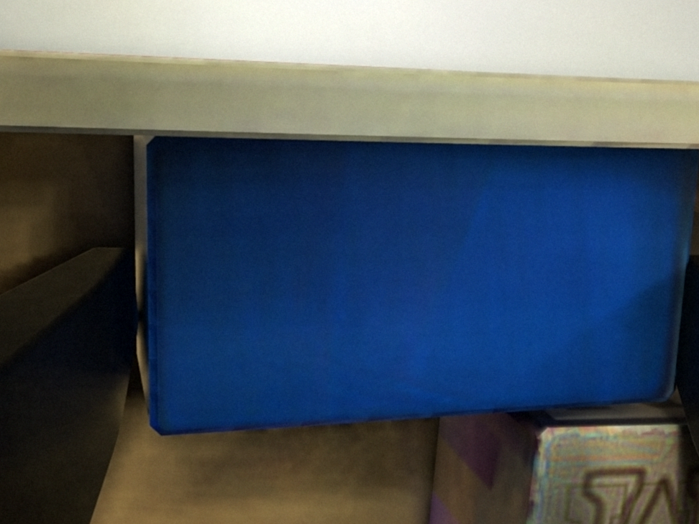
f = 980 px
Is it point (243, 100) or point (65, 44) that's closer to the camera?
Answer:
Between point (243, 100) and point (65, 44), the lens is nearest to point (243, 100).
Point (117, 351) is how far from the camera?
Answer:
From the look of it, point (117, 351) is 4.0 inches from the camera.
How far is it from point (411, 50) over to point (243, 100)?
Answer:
Straight-line distance, point (411, 50) to point (243, 100): 2.8 inches.
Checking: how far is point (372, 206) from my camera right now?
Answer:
In this image, the depth of point (372, 206) is roughly 3.8 inches.
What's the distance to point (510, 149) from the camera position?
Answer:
The depth of point (510, 149) is 3.9 inches.
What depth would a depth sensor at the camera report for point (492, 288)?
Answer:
Point (492, 288) sits 4.0 inches from the camera.
